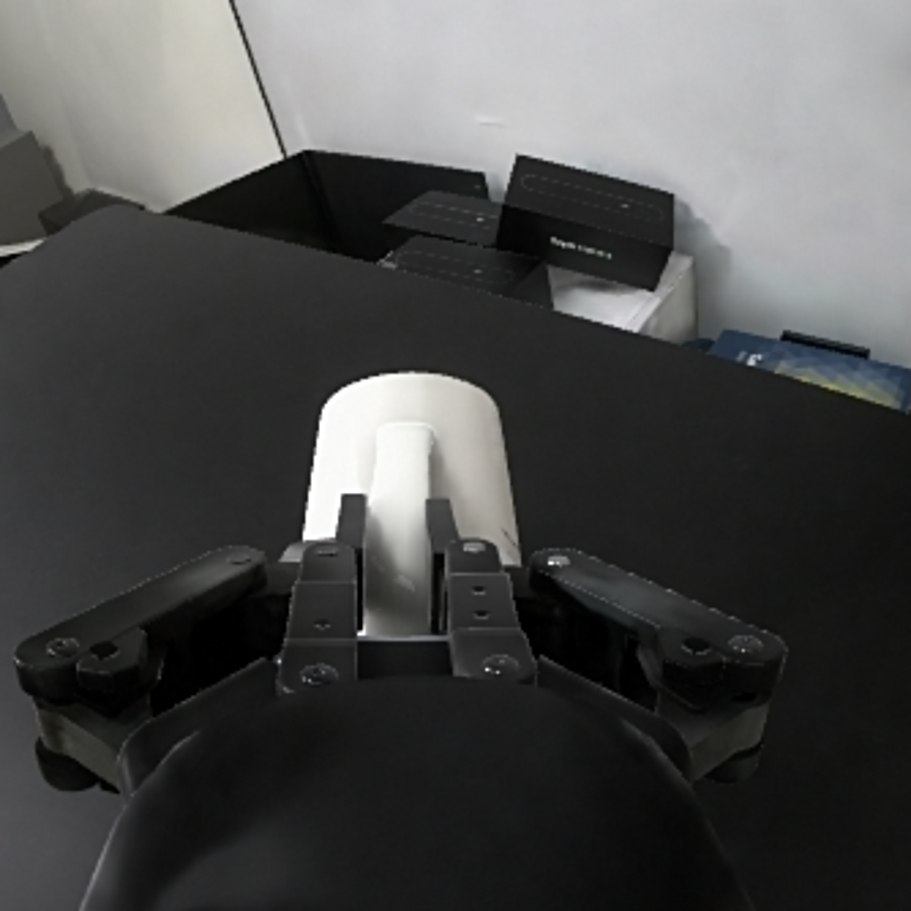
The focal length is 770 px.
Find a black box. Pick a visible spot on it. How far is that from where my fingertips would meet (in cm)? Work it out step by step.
Where the fingertips would meet: pixel (396, 534), depth ≈ 20.5 cm
Black box: pixel (574, 216), depth ≈ 83.4 cm
Ahead = object depth - fingertip depth = 83.4 - 20.5 = 62.9 cm
Right of the fingertips ≈ 21.0 cm
Down from the fingertips ≈ -20.8 cm
Distance = √(ahead² + right² + down²) = √(62.9² + 21.0² + (-20.8)²) = 69.5 cm
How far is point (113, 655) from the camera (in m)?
0.11
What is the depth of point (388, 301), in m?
0.61
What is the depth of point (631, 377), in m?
0.46
